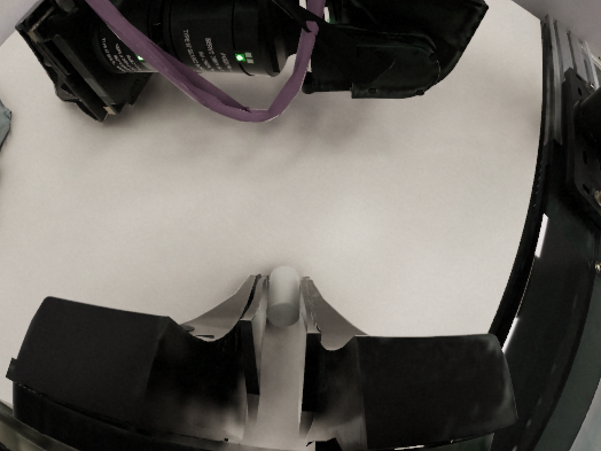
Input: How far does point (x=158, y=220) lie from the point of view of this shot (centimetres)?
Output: Approximately 16 centimetres
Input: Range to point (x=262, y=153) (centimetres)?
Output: Approximately 17 centimetres
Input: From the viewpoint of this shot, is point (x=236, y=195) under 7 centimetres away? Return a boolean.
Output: False
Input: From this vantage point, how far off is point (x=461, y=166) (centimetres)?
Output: Approximately 18 centimetres
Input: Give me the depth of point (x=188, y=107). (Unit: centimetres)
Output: Approximately 18 centimetres
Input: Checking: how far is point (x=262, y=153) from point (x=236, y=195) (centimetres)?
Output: Approximately 3 centimetres
